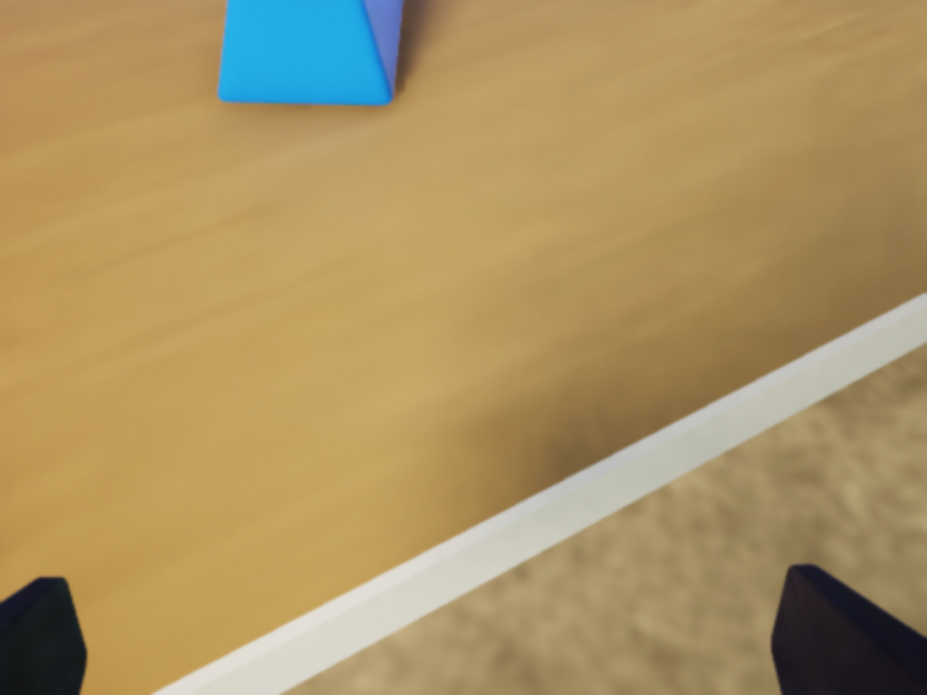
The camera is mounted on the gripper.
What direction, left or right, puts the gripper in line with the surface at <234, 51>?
Left
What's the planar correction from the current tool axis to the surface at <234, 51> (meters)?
Left by 0.065 meters, up by 0.019 meters
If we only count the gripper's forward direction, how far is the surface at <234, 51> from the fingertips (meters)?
0.227 meters
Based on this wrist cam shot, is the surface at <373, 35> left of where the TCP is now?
Yes
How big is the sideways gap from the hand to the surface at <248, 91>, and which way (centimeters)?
Left by 6.2 centimeters
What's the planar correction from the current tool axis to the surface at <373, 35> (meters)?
Left by 0.019 meters, up by 0.024 meters
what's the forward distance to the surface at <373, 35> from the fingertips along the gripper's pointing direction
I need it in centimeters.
22.8 centimeters
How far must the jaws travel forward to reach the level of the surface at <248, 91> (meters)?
0.230 meters
